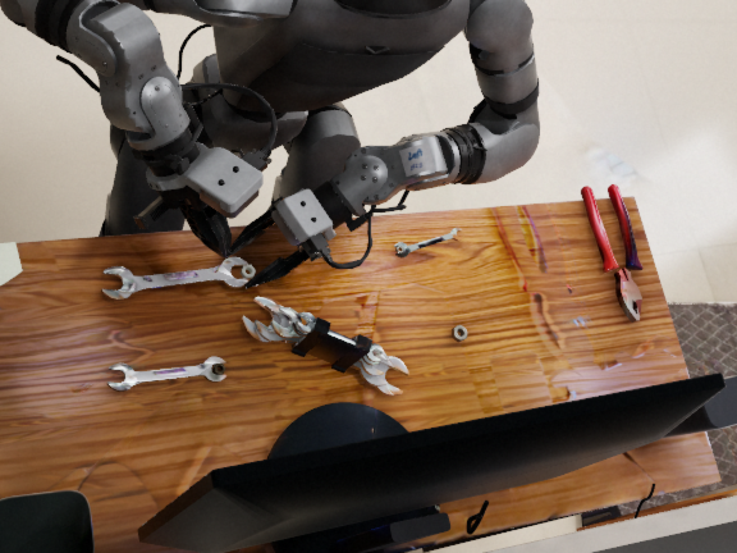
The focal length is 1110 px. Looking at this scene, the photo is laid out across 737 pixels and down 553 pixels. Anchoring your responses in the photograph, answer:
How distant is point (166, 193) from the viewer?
1.014 meters

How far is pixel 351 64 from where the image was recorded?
108.2 cm

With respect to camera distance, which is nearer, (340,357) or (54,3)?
(54,3)

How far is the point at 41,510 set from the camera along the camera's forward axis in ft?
2.988

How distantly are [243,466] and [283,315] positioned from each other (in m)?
0.426

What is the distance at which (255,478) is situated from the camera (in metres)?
0.801

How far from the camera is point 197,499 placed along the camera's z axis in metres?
0.833

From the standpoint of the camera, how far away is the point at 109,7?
38.35 inches

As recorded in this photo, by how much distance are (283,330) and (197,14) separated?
0.361m

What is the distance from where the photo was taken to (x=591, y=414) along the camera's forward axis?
92.9 centimetres

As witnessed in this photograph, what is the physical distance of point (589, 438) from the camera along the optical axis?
948 mm

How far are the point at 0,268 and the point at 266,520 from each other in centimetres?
45.8

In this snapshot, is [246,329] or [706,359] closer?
[246,329]

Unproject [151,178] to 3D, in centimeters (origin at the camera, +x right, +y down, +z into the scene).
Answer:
(-19.9, -9.0, 101.1)

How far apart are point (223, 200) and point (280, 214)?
6.57 inches

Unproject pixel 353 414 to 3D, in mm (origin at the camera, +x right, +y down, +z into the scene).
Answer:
(-16, 152, 1220)

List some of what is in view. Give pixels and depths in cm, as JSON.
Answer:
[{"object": "red handled pliers", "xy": [631, 310], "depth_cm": 141.6}, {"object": "desk monitor", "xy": [375, 489], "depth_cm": 86.5}]
